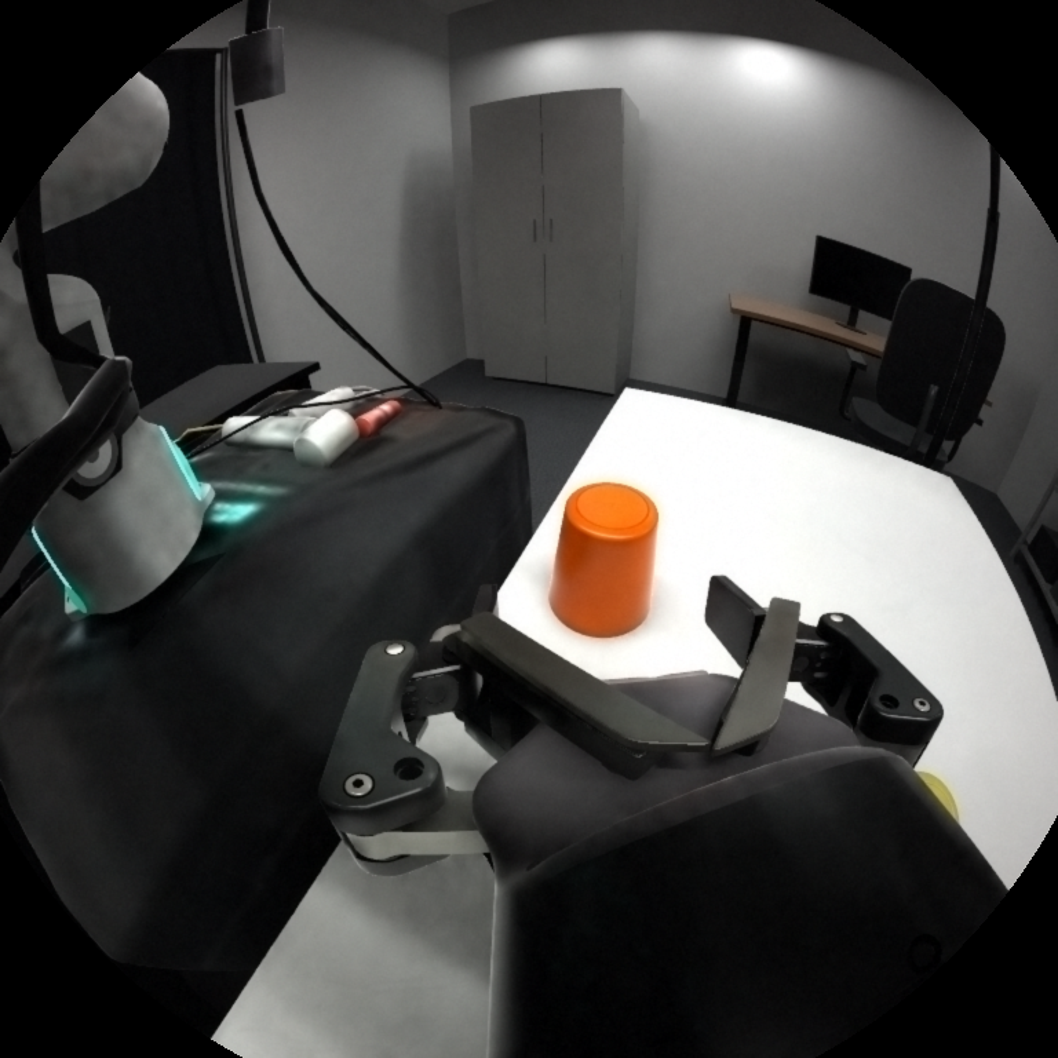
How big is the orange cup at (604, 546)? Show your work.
Physical span ≈ 10.4 cm
Opposite edges: (595, 637), (612, 482)
Apparent span = sqrt((612 - 595)^2 + (637 - 482)^2) = 156 px
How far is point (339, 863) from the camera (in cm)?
15.5
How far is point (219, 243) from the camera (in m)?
1.041
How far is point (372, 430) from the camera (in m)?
0.387
